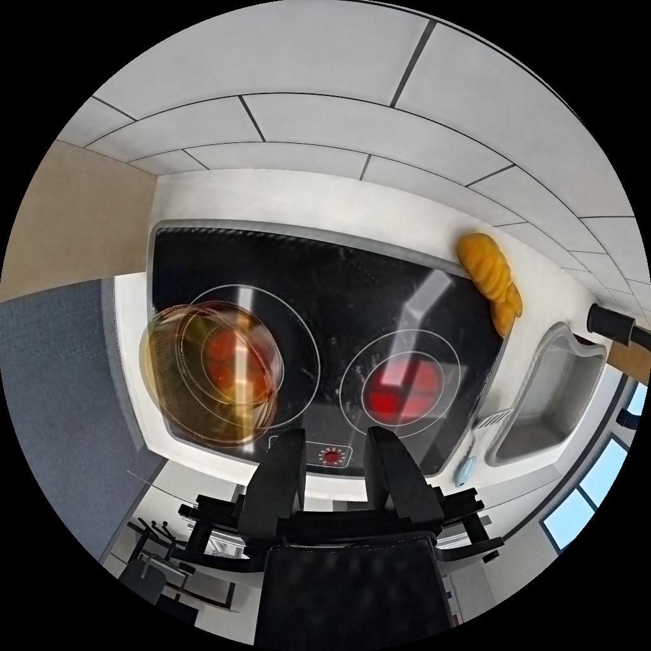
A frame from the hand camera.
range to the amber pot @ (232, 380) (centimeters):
14.3
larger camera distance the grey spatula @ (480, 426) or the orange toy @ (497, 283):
grey spatula
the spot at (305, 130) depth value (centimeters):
6.7
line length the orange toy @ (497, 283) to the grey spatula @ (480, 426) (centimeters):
12.7
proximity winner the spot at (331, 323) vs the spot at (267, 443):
spot at (331, 323)
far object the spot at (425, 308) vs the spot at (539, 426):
spot at (539, 426)
